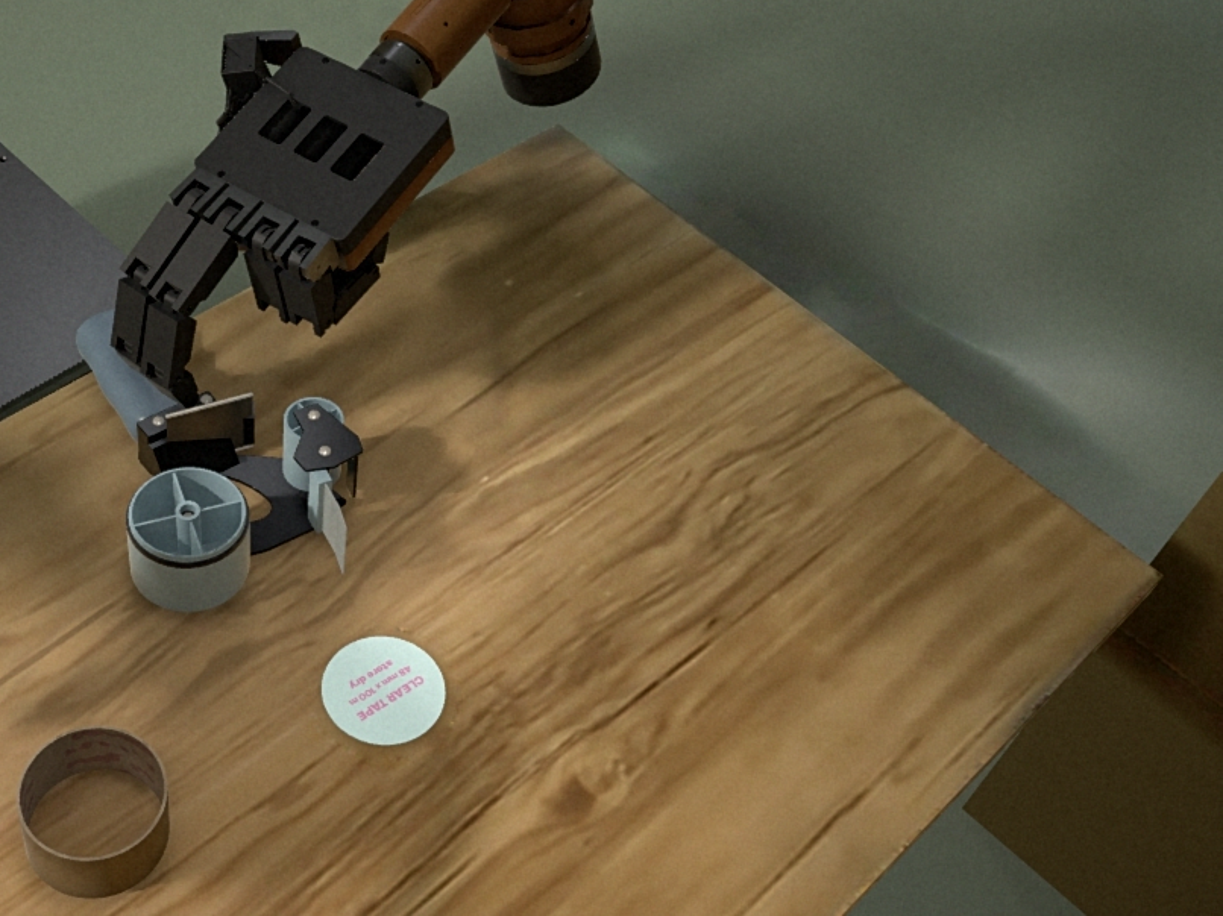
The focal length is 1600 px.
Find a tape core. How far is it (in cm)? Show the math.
Location: (64, 762)
Endpoints: (83, 726), (104, 897)
Span in pixels = sqrt((104 - 83)**2 + (897 - 726)**2) = 172 px
Real span ~ 9.3 cm
Distance from the camera = focal length * real span / span in pixels = 1600 * 9.3 / 172 = 86.5 cm
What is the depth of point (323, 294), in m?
1.008
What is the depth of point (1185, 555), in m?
1.432
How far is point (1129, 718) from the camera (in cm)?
158.0
